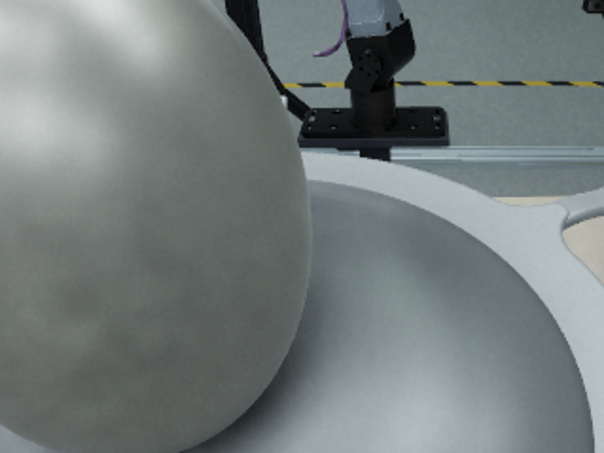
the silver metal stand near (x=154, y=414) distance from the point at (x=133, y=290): 0.008 m
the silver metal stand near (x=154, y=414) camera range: 0.029 m
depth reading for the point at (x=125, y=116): 0.023 m
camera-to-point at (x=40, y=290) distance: 0.023 m
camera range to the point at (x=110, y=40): 0.023 m
